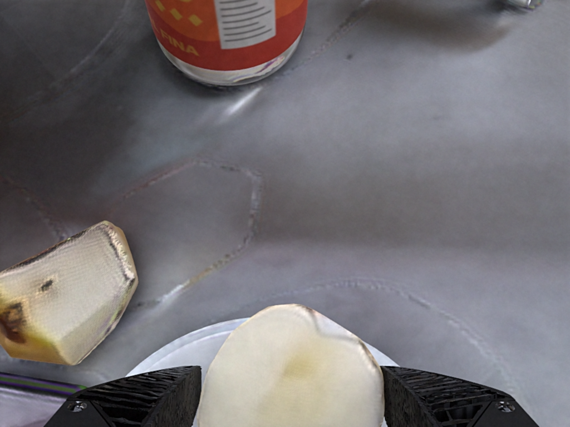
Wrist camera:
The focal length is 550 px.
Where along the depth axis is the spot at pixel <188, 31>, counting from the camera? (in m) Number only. 0.293
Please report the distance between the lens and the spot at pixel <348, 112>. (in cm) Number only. 33.3
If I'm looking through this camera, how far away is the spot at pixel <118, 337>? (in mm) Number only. 277
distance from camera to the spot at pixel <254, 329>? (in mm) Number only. 194
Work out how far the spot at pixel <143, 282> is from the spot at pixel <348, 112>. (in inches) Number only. 6.1
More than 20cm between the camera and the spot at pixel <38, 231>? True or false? True.
